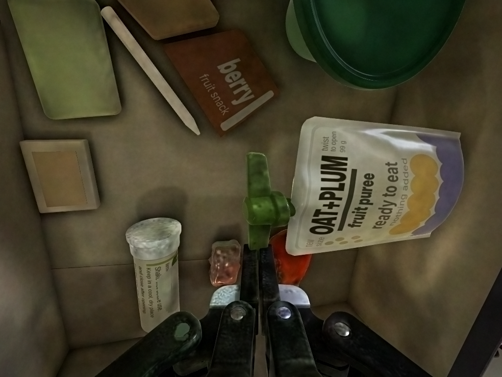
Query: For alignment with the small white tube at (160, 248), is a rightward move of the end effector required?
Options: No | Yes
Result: No
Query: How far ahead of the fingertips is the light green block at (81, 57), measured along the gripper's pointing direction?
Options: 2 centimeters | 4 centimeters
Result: 4 centimeters
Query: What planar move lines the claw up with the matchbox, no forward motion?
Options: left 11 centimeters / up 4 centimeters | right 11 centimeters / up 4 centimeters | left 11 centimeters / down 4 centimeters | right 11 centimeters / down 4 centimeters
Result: left 11 centimeters / up 4 centimeters
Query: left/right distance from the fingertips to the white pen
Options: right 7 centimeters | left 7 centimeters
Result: left 7 centimeters
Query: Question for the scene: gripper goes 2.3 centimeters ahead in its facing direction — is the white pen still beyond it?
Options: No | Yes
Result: Yes
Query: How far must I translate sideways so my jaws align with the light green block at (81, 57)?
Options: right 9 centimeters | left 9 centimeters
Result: left 9 centimeters
